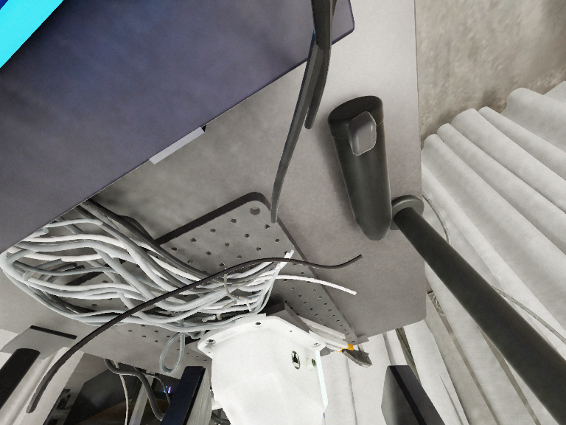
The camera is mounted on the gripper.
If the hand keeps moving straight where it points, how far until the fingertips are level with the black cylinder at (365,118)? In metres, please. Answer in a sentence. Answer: Along the gripper's pointing direction, the black cylinder lies ahead of the fingertips by 0.084 meters.
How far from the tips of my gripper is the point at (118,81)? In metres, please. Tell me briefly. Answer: Distance from the fingertips to the point at (118,81): 0.124 meters.
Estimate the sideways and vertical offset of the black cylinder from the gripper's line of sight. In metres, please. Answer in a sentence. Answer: Pointing the fingers straight at the black cylinder calls for a shift of 0.048 meters right and 0.102 meters up.
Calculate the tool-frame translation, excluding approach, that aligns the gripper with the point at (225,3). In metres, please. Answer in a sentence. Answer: The in-plane displacement between the gripper axis and the point at (225,3) amounts to 0.023 meters left and 0.124 meters up.
